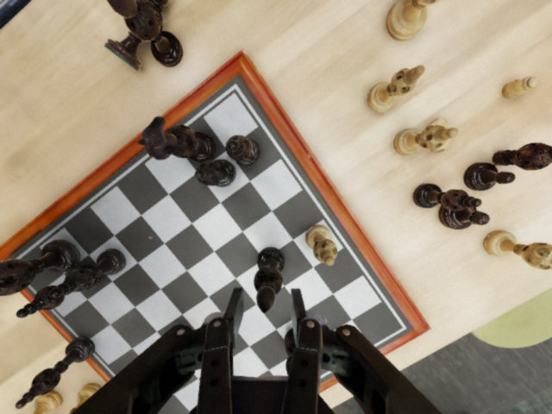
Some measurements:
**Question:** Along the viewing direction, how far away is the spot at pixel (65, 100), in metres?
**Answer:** 0.239

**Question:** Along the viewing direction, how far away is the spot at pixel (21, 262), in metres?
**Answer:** 0.197

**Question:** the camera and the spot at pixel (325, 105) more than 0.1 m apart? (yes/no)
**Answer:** yes

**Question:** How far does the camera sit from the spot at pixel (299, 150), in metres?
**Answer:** 0.225

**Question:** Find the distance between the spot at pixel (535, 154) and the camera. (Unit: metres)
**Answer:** 0.201

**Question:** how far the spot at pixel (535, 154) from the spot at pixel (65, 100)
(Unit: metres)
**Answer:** 0.477

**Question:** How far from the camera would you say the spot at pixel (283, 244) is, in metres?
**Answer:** 0.240

